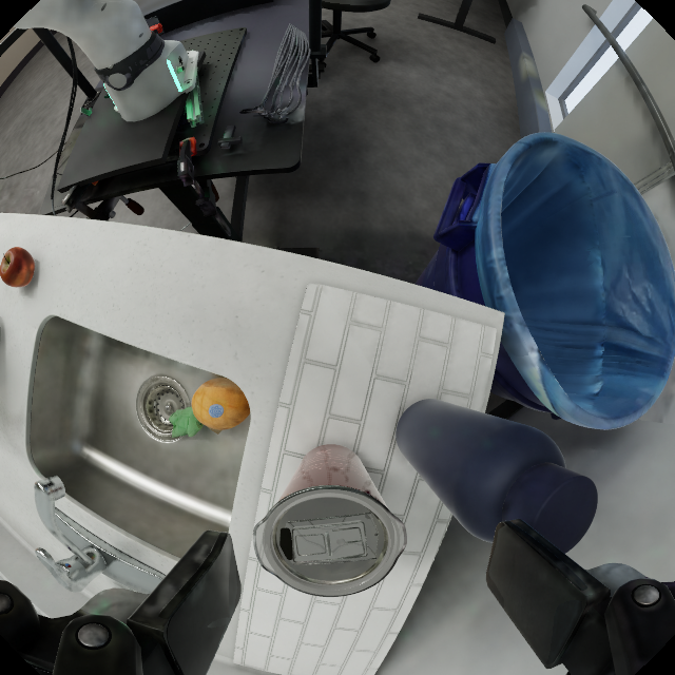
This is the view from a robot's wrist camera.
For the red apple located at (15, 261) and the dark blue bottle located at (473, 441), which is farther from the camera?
The red apple.
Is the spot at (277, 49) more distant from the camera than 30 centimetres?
Yes.
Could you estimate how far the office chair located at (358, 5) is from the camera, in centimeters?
~88.1 centimetres.
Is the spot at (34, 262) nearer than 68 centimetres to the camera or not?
Yes.
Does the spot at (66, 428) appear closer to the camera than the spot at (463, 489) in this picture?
No.
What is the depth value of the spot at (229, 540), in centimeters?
~5.9 centimetres.
